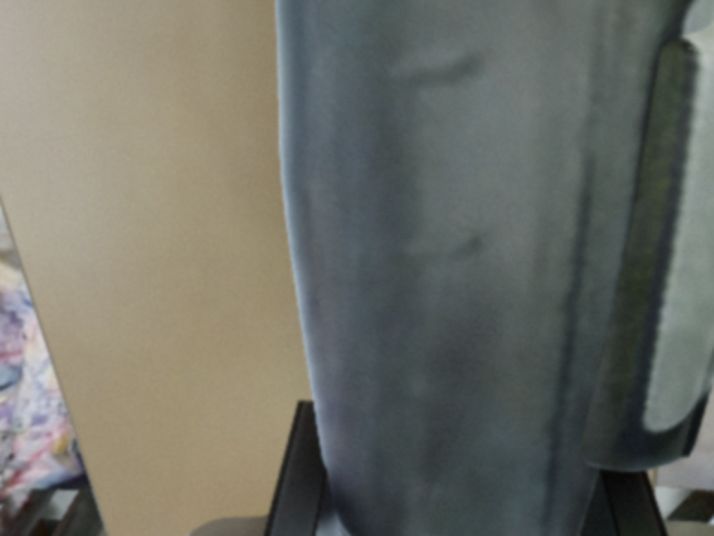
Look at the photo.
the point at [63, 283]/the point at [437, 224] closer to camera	point at [437, 224]
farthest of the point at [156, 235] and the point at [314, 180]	point at [156, 235]
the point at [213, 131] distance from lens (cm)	19
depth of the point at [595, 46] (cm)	9
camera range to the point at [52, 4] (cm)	18
